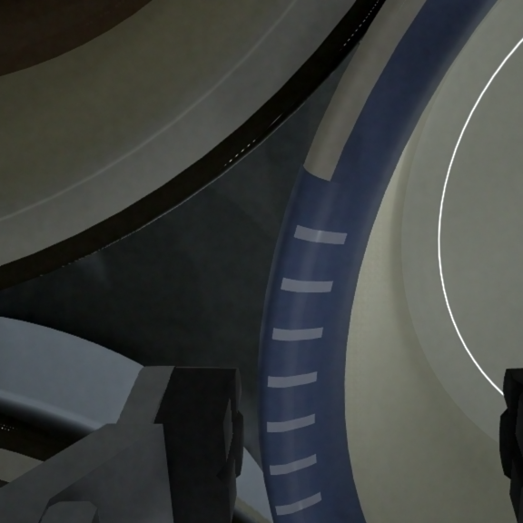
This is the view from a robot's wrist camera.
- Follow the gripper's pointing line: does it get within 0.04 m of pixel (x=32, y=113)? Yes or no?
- no
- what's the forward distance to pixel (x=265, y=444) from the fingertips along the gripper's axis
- ~5.0 cm
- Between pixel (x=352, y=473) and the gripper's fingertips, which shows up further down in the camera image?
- pixel (x=352, y=473)
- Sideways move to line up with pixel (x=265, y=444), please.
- left: 2.4 cm
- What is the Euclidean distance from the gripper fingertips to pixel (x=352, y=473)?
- ~9.8 cm
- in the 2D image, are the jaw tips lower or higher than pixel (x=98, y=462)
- higher
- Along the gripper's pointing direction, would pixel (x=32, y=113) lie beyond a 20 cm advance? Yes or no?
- no
